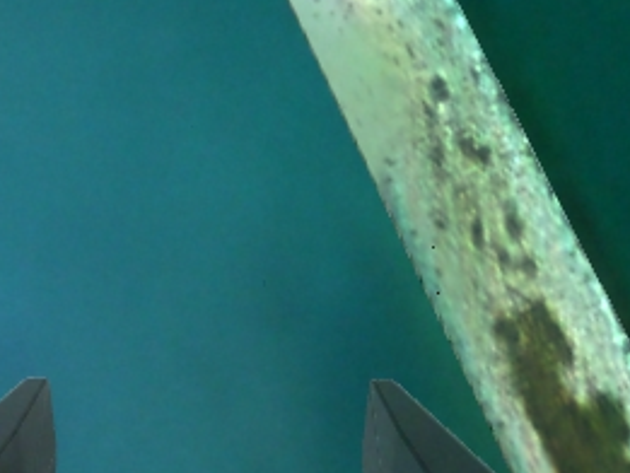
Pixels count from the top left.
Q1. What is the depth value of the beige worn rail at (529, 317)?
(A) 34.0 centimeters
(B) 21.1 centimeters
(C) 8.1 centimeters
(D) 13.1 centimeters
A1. B

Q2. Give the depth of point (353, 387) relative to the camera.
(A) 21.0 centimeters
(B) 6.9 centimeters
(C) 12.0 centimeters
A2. A

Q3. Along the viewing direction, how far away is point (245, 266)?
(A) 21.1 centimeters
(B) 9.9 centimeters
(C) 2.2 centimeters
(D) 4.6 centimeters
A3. A

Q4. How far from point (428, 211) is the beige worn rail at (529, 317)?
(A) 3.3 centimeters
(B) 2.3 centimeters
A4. A

